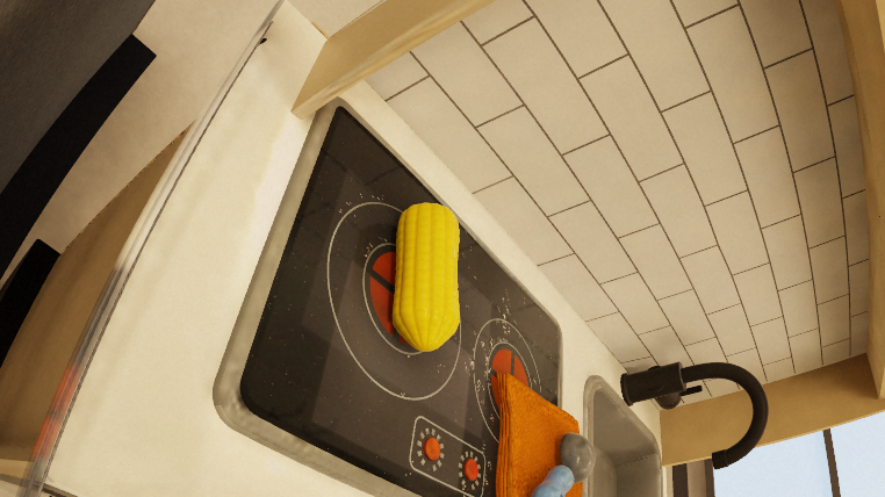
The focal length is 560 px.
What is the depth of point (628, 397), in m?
0.530
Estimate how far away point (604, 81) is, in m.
0.306
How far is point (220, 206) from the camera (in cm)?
22.0
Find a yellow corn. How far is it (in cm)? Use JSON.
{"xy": [424, 271], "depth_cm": 26.6}
